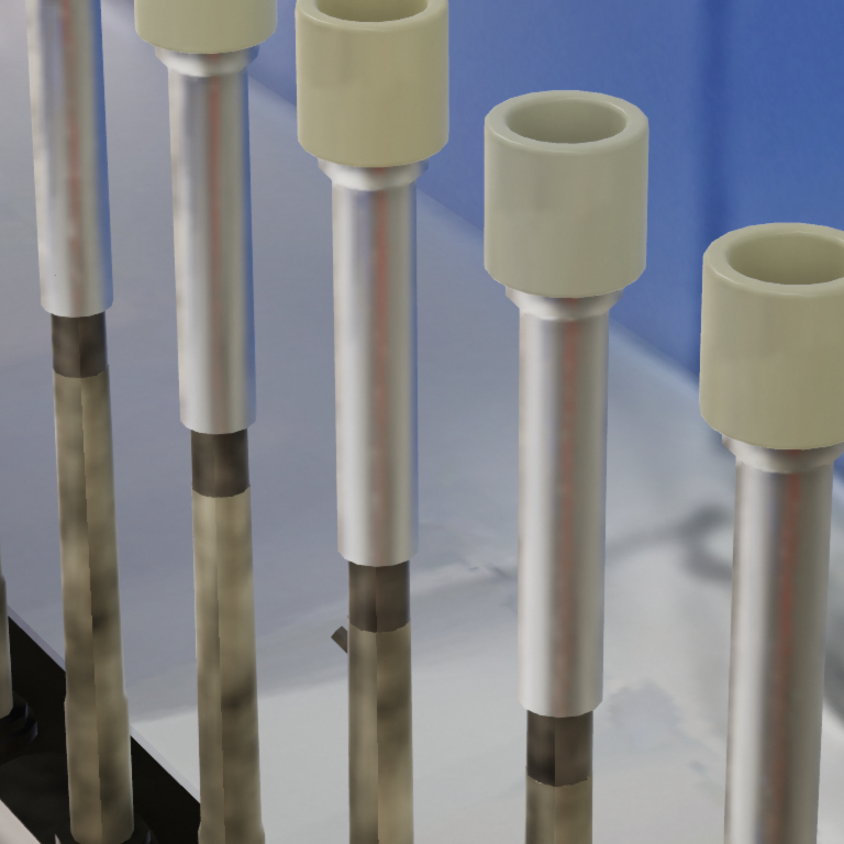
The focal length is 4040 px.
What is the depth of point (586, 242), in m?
0.521
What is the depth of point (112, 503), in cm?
69.5
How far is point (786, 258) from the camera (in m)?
0.494
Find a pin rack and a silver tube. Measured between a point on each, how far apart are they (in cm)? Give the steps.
Pin rack: pixel (63, 785), depth ≈ 74.5 cm
Silver tube: pixel (79, 110), depth ≈ 65.9 cm
Offset across the image ≈ 11.8 cm
Depth offset = 74.5 - 65.9 = 8.6 cm
Straight-line distance = √(offset across the image² + depth offset²) = √(11.8² + 8.6²) = 14.6 cm
